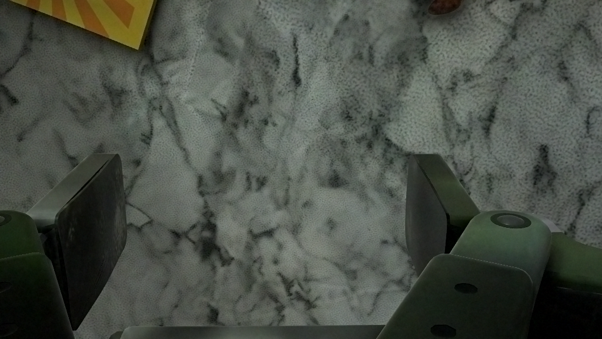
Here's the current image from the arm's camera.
I need to know: is the point at (472, 205) nearer the camera than the point at (99, 123) is? Yes or no?
yes

Next: the point at (595, 18) or the point at (181, 291), which is closer to the camera? Use a full sentence.
Looking at the point at (595, 18) and the point at (181, 291), the camera sits closer to the point at (595, 18).

the depth at the point at (534, 118)? Round it. Use a full sentence.
The camera is separated from the point at (534, 118) by 40 cm.

